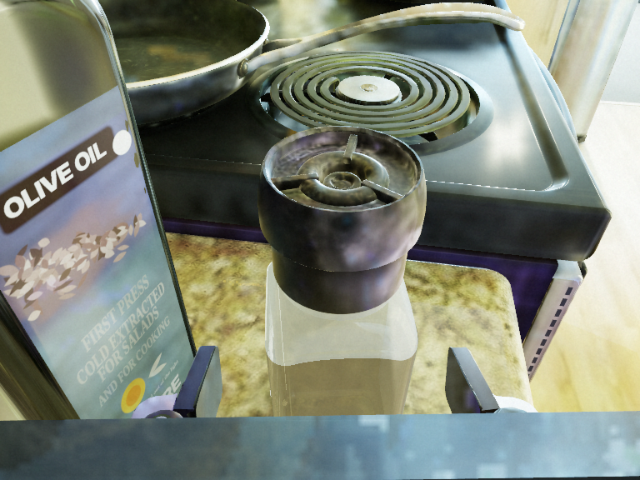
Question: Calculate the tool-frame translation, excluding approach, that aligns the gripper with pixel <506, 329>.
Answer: right: 117 millimetres, then down: 54 millimetres

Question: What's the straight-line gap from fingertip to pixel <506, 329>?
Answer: 170 millimetres

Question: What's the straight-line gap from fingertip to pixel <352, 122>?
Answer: 261 millimetres

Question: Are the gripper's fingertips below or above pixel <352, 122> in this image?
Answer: below

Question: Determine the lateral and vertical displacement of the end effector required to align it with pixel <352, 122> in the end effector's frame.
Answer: right: 22 millimetres, then up: 66 millimetres

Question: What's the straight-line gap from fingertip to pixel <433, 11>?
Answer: 310 millimetres

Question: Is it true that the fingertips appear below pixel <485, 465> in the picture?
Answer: no

